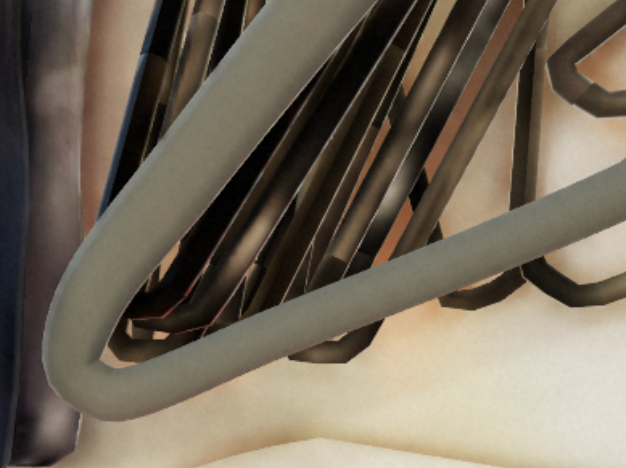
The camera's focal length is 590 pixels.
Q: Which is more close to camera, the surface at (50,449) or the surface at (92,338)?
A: the surface at (92,338)
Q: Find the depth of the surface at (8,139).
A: 6.5in
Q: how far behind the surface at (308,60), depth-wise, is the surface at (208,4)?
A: 0.9in
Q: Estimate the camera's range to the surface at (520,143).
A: 7.3in
